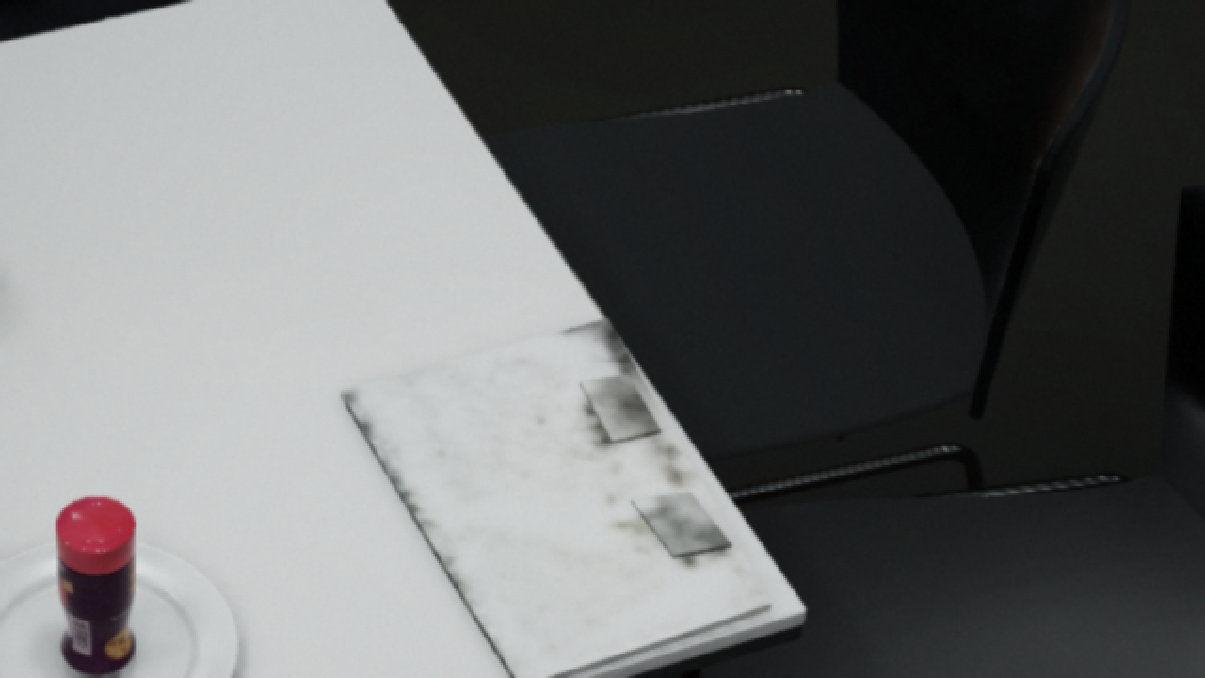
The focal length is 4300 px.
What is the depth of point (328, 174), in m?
3.157
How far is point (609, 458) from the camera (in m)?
2.951
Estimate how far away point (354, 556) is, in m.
2.879
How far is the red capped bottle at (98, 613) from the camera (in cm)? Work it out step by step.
Real size ≈ 4.2 cm
Edges: (64, 613), (129, 613)
Apparent size = 129 - 64 = 65 px
Depth = focal length · real size / apparent size = 4300 · 4.2 / 65 = 277.8 cm
